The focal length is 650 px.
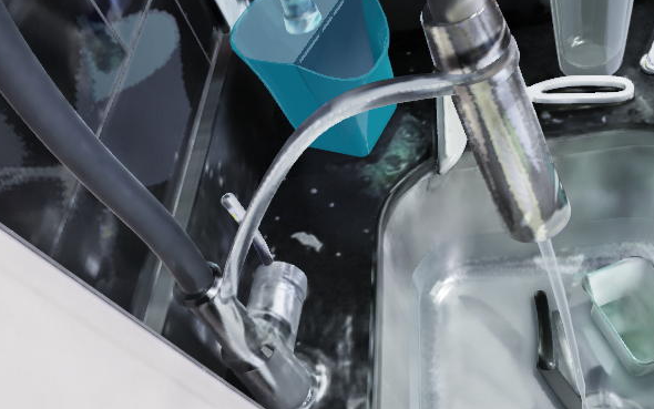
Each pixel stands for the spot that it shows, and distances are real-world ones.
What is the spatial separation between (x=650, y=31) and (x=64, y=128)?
0.577m

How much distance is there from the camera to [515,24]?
70.4 centimetres

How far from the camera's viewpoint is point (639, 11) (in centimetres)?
66.4

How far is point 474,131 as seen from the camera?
0.902 feet

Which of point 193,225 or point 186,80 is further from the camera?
point 186,80

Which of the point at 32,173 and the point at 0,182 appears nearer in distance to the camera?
the point at 0,182

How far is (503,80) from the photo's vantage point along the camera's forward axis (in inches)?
9.89

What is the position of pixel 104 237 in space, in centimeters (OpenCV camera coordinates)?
(-14.7, 2.2, 42.8)

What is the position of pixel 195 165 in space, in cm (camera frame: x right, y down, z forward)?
(-11.2, -3.3, 55.0)

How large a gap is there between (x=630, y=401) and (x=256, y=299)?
37.5 cm

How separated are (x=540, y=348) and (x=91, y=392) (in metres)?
0.462

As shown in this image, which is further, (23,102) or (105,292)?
(105,292)

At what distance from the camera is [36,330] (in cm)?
31.3

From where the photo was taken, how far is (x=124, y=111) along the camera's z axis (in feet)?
1.539

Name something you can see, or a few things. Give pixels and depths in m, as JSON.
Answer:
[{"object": "steel sink", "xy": [457, 207], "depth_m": 0.668}, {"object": "white squeegee", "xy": [604, 80], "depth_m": 0.606}, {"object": "small pale green tub", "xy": [633, 288], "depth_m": 0.656}]

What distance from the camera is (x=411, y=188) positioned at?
633 mm

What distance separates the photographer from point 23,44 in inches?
10.53

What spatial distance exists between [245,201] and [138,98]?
16.9 cm
